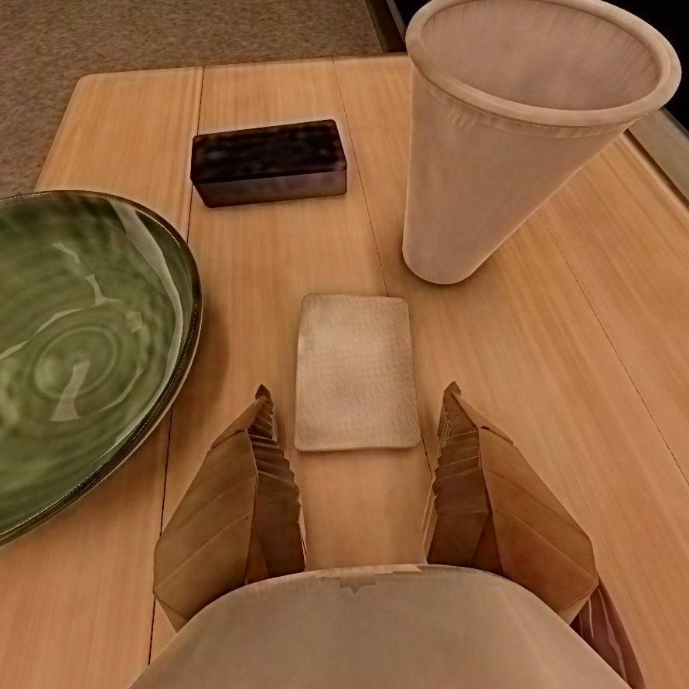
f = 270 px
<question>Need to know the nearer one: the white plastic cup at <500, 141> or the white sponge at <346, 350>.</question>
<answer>white plastic cup</answer>
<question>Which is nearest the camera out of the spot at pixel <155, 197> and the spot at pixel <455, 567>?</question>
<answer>spot at pixel <455, 567></answer>
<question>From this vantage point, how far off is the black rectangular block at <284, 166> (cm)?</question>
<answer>23</answer>
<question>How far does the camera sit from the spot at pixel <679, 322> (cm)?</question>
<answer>20</answer>
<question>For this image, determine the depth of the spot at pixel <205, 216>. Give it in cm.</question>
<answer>24</answer>
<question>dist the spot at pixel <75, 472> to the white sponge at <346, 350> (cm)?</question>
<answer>15</answer>
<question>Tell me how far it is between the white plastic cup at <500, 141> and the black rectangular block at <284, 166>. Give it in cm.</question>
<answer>18</answer>
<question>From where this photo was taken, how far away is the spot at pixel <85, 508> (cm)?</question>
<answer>15</answer>
